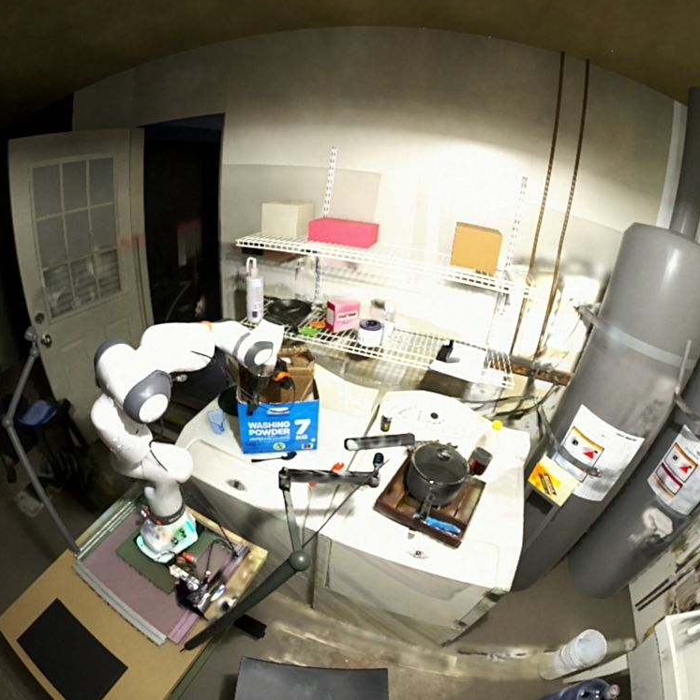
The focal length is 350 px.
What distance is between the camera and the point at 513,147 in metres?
1.168

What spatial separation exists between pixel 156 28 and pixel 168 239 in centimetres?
159.0

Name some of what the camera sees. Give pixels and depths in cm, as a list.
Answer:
- white cylindrical container (567,661): 95.4 cm
- black frying pan (289,316): 162.8 cm
- baking soda box (549,476): 114.2 cm

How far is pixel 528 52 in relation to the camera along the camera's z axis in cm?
94.7

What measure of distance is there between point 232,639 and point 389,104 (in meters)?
2.549

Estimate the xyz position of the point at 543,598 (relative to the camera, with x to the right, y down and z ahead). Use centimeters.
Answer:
(114.5, 146.9, 150.9)

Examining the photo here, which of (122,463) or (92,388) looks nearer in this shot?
(122,463)

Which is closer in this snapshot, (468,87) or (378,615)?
(468,87)

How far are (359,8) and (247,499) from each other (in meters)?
1.915

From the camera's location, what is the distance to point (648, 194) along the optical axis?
3.384ft

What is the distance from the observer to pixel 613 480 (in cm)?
110.9

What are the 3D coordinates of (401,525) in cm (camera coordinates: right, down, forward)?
(17.3, 58.9, 108.2)

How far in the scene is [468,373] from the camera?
132.1 centimetres

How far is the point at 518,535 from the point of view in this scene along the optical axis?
1.012 m

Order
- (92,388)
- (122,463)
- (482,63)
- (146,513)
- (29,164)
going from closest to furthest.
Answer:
(122,463) < (146,513) < (482,63) < (29,164) < (92,388)

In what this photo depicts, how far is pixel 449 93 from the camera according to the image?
3.746 feet

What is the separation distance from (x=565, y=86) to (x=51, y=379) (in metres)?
3.059

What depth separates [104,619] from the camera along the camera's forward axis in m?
0.672
